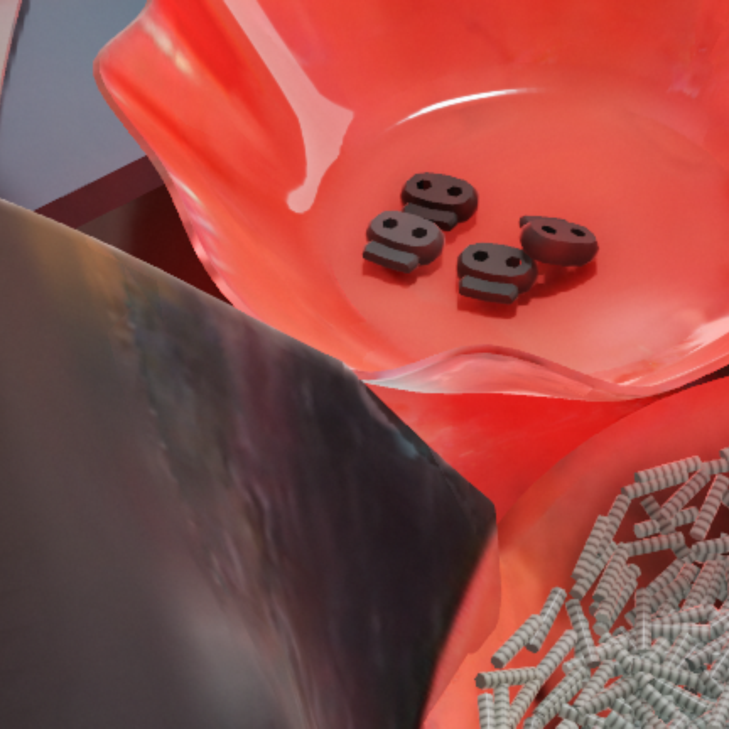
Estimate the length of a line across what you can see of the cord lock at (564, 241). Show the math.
Actual span ≈ 2.2 cm
Edge pixels: (518, 236), (598, 246)
Span in pixels = √((598 − 518)² + (246 − 236)²) = 81 px
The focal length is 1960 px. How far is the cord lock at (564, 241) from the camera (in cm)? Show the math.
Depth = focal length × actual span / span in pixels = 1960 × 2.2 / 81 = 53.2 cm
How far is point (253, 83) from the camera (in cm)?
54.3
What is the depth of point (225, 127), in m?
0.53
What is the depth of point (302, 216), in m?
0.54
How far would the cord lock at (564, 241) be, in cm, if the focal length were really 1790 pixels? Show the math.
Depth = focal length × actual span / span in pixels = 1790 × 2.2 / 81 = 48.6 cm
